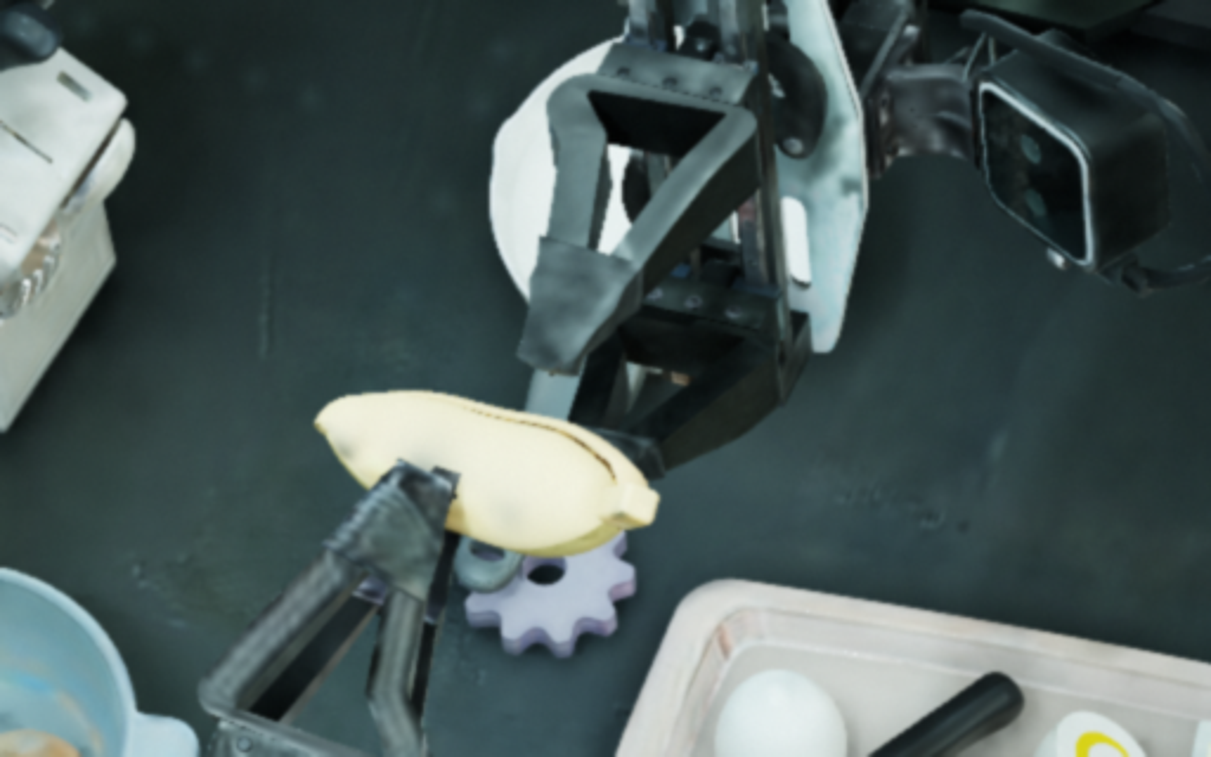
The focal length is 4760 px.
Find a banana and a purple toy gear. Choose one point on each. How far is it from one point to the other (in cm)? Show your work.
Banana: pixel (500, 505), depth ≈ 113.1 cm
Purple toy gear: pixel (599, 568), depth ≈ 143.7 cm
Gap across the image ≈ 3.6 cm
Depth gap = 143.7 - 113.1 = 30.6 cm
Total distance = √(gap across the image² + depth gap²) = √(3.6² + 30.6²) = 30.8 cm
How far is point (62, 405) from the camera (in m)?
1.49
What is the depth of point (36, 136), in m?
1.41
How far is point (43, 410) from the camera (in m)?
1.49
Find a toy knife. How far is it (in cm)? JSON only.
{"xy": [968, 715], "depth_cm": 138.9}
